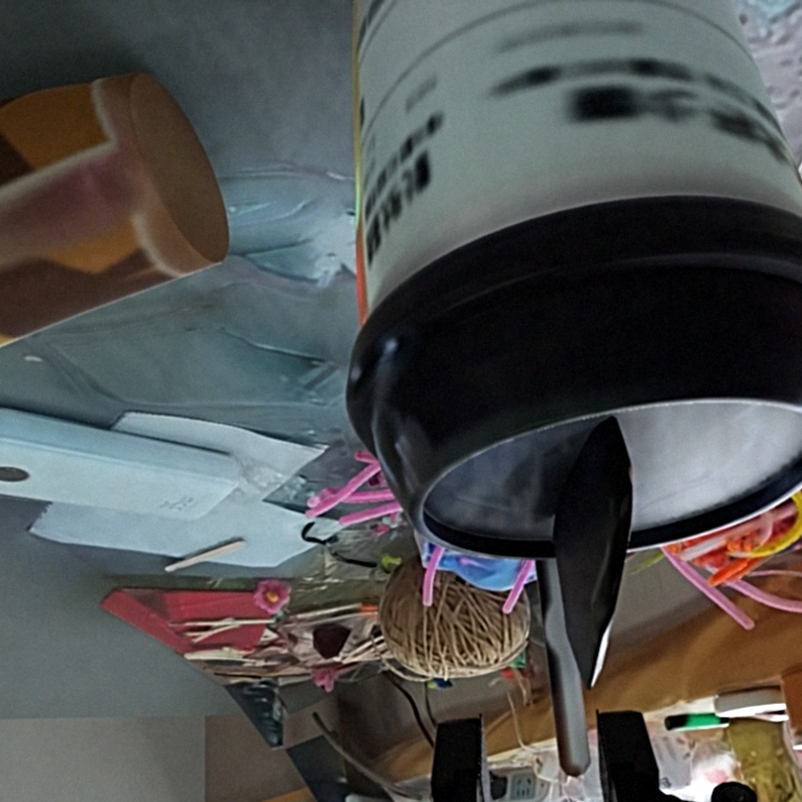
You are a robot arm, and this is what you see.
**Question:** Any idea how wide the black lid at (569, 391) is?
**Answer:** About 8.0 cm, judging by the image.

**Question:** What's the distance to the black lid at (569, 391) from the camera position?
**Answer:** Somewhere near 11.7 cm.

